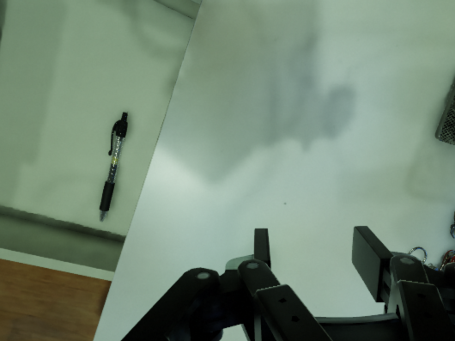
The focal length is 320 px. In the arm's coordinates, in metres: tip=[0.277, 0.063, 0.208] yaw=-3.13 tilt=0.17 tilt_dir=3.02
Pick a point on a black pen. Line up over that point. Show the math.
Black pen: pixel (119, 142)
Spot straight below the gripper: (261, 179)
Gap right in the image ~ -0.147 m
Gap up in the image ~ 0.022 m
Image right, in the arm's axes = (cos(yaw), sin(yaw)) = (cos(-3.13), sin(-3.13)) = (-1.000, -0.012)
Image up, in the arm's axes = (-sin(yaw), cos(yaw)) = (0.012, -1.000)
Move = gap right * image right + gap up * image up = -0.147 * (-1.000, -0.012) + 0.022 * (0.012, -1.000) = (0.147, -0.020) m
Target = tip + move = (0.277, 0.063) + (0.147, -0.020) = (0.424, 0.043) m
Length of the move = sqrt(0.147**2 + (-0.020)**2) = 0.148 m
Already lined up (within 0.02 m)? 0.148 >= 0.02, so no
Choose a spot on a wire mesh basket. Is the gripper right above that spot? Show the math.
Wire mesh basket: pixel (444, 128)
Spot straight below the gripper: (261, 179)
Gap right in the image ~ 0.186 m
Gap up in the image ~ 0.042 m
Image right, in the arm's axes = (cos(yaw), sin(yaw)) = (cos(-3.13), sin(-3.13)) = (-1.000, -0.012)
Image up, in the arm's axes = (-sin(yaw), cos(yaw)) = (0.012, -1.000)
Move = gap right * image right + gap up * image up = 0.186 * (-1.000, -0.012) + 0.042 * (0.012, -1.000) = (-0.185, -0.044) m
Target = tip + move = (0.277, 0.063) + (-0.185, -0.044) = (0.092, 0.019) m
Length of the move = sqrt((-0.185)**2 + (-0.044)**2) = 0.190 m
Lined up (within 0.02 m)? 0.190 >= 0.02, so no
